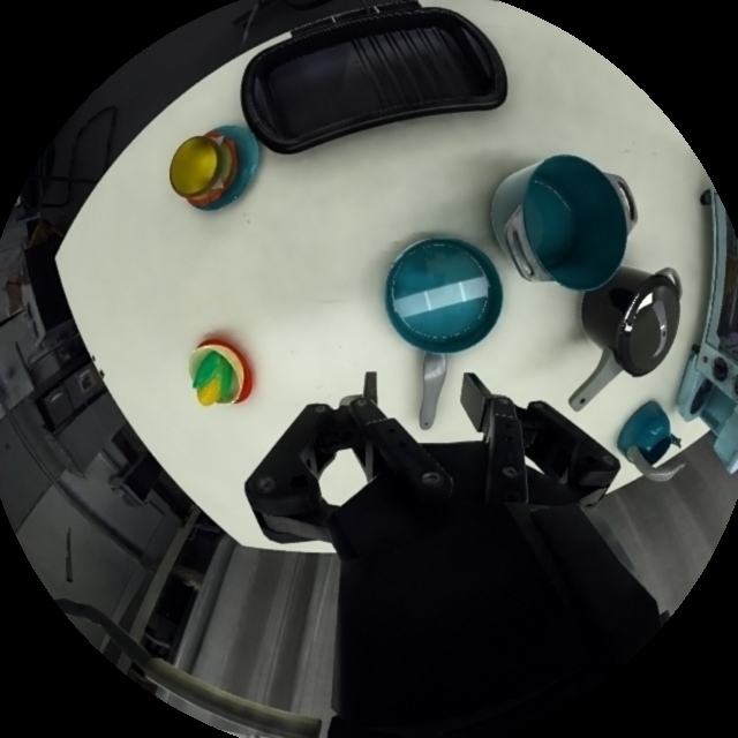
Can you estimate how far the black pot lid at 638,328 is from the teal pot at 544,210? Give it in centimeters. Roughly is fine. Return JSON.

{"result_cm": 15}

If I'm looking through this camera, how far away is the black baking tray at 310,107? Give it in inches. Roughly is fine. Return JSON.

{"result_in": 7}

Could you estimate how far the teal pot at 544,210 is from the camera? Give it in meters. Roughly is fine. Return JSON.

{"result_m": 0.20}

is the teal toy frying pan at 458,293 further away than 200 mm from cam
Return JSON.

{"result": true}

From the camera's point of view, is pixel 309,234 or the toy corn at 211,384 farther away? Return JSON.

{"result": "toy corn at 211,384"}

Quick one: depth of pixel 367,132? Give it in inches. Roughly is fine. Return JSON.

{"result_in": 7}

